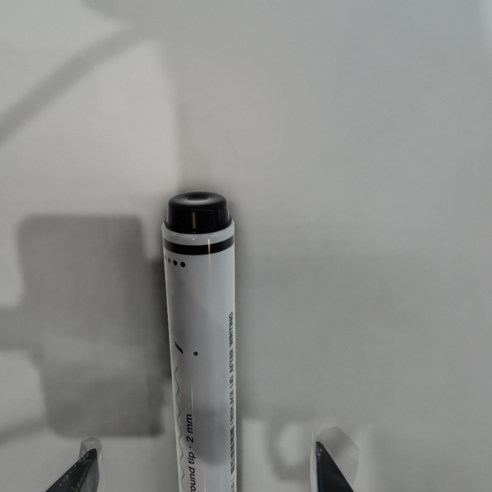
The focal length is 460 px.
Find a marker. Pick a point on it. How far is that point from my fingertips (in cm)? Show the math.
Where the fingertips would meet: at (206, 472), depth ≈ 9.8 cm
Marker: at (208, 449), depth ≈ 10.8 cm
Forward = object depth - fingertip depth = 10.8 - 9.8 = 1.0 cm
Right of the fingertips ≈ -0.1 cm
Down from the fingertips ≈ 0.1 cm
Total distance = sqrt(forward^2 + right^2 + down^2) = sqrt(1.0^2 + (-0.1)^2 + 0.1^2) = 1.0 cm
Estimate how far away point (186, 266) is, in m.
0.094
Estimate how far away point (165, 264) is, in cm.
9.8
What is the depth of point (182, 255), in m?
0.094
